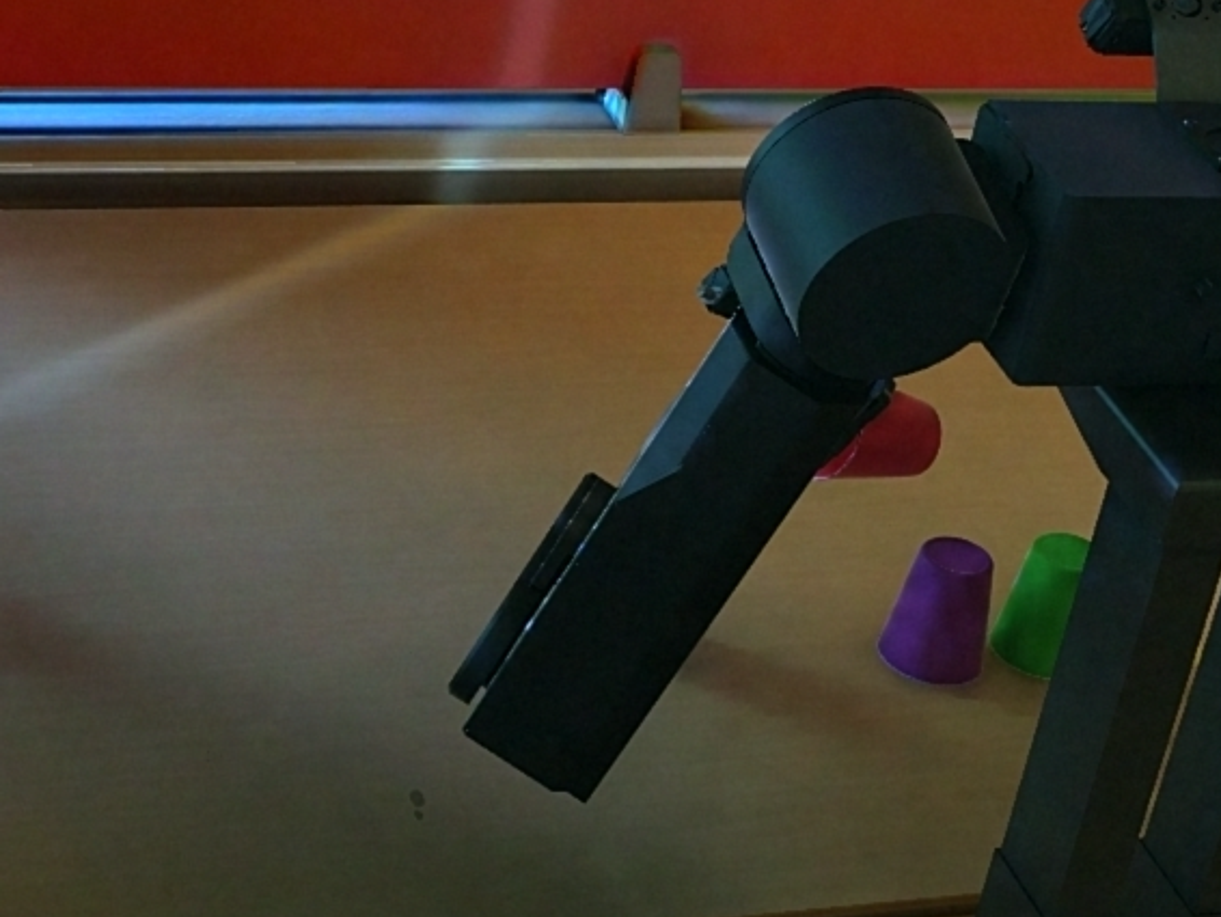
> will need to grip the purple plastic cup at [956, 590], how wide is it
6 cm.
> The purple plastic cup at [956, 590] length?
10 cm.
